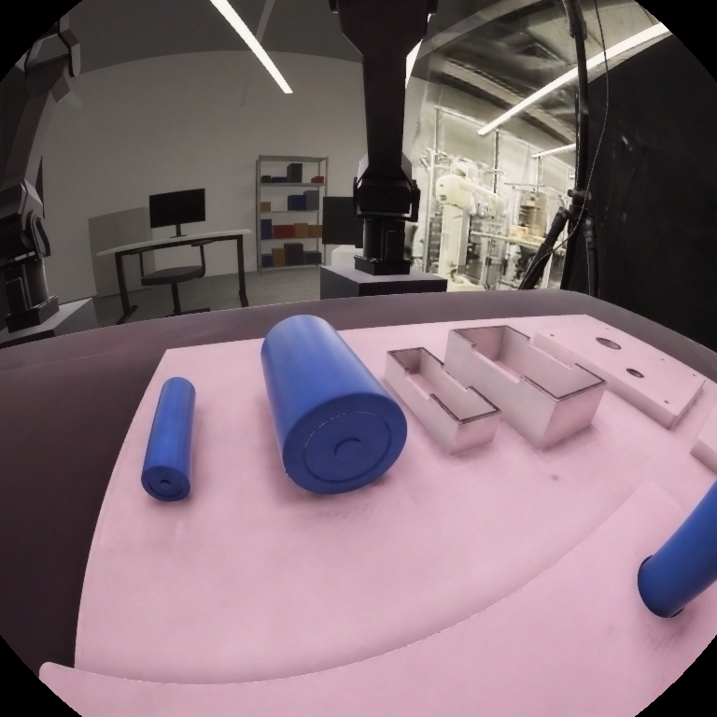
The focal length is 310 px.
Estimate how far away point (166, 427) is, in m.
0.078
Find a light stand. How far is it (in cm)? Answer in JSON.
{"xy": [576, 210], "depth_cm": 43.6}
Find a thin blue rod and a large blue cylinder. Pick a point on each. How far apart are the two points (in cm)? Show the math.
Thin blue rod: at (171, 442), depth: about 7.3 cm
Large blue cylinder: at (334, 414), depth: about 6.7 cm
Offset across the image: about 4.8 cm
Depth offset = 7.3 - 6.7 = 0.6 cm
Distance = sqrt(offset across the image^2 + depth offset^2) = sqrt(4.8^2 + 0.6^2) = 4.8 cm
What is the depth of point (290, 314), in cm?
24.5
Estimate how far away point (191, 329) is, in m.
0.209
